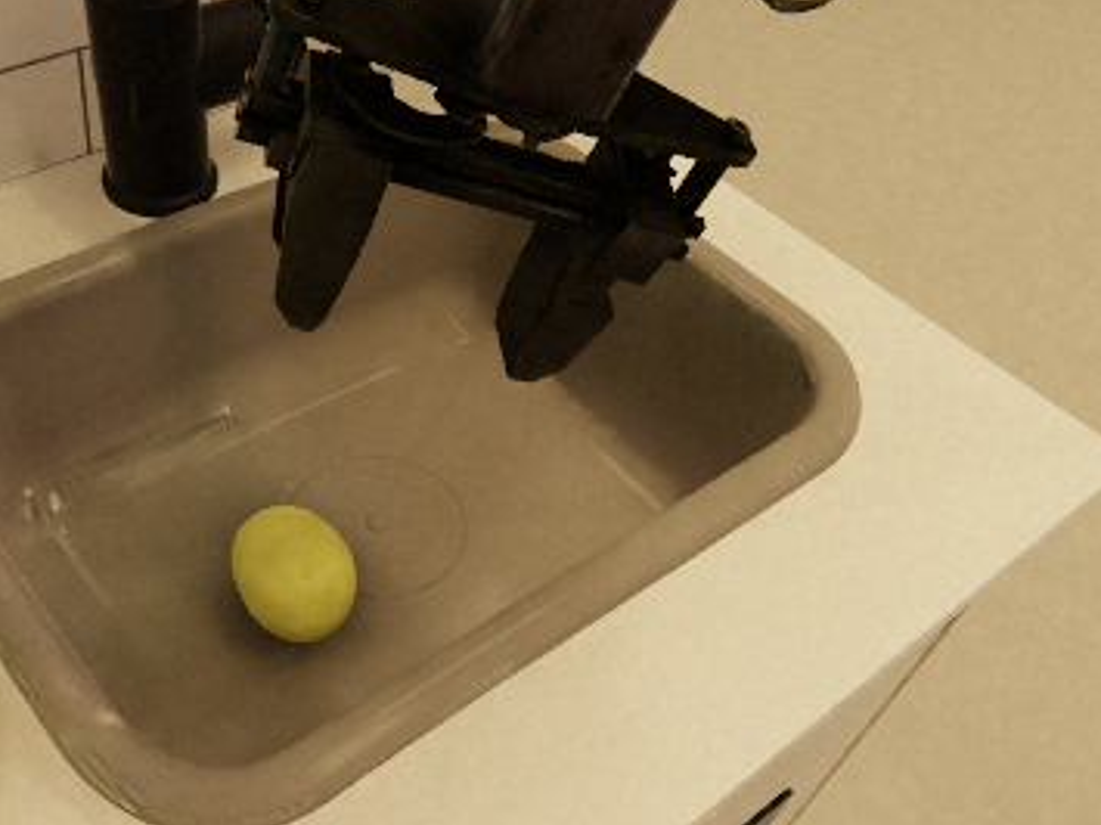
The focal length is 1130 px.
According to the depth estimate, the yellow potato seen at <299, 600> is 12in from the camera.
